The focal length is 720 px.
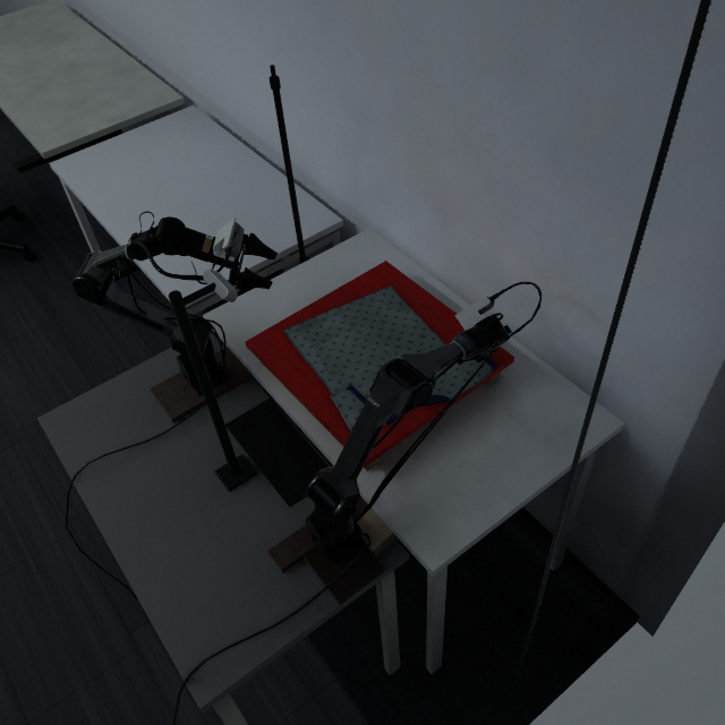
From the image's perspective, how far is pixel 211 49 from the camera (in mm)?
2586

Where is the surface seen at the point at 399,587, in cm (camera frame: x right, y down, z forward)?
(11.5, 70.1, 224.8)

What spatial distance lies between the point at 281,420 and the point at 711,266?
103.9 centimetres

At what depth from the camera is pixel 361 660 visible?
210.5cm

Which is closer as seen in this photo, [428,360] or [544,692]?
[428,360]

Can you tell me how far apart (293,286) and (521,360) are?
696 mm

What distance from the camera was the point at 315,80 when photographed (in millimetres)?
2104

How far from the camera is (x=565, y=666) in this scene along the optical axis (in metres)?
2.060

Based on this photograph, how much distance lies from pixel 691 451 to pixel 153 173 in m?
1.952

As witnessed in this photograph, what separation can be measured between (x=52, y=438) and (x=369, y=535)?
866 mm

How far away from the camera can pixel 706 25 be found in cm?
109.0

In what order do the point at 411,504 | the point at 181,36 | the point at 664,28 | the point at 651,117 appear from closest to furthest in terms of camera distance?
the point at 664,28
the point at 651,117
the point at 411,504
the point at 181,36

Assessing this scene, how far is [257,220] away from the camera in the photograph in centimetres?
233.1

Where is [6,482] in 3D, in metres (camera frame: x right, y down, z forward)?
(-1.286, 0.431, 2.603)

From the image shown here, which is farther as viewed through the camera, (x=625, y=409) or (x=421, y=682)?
(x=421, y=682)

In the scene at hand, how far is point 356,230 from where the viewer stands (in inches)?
92.97

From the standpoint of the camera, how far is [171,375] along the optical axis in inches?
77.18
